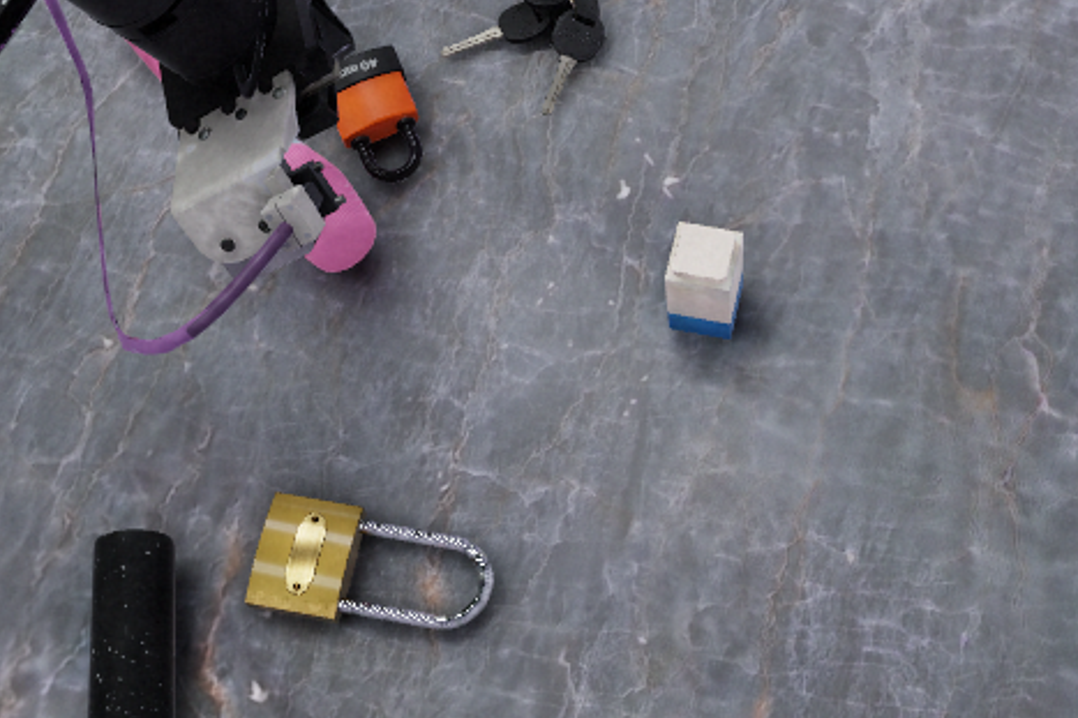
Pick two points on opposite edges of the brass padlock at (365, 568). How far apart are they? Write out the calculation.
Real size ≈ 11.6 cm
Edge pixels: (256, 548), (491, 591)
Apparent size = √((491 - 256)² + (591 - 548)²) = 239 px
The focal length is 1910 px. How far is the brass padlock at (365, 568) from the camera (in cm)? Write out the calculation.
Distance from the camera = focal length × real size / apparent size = 1910 × 11.6 / 239 = 92.7 cm
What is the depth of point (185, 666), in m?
0.917
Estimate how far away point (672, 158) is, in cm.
100.3
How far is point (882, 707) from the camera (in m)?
0.886
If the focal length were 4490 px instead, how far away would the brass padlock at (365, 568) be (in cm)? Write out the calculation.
Distance from the camera = focal length × real size / apparent size = 4490 × 11.6 / 239 = 217.9 cm
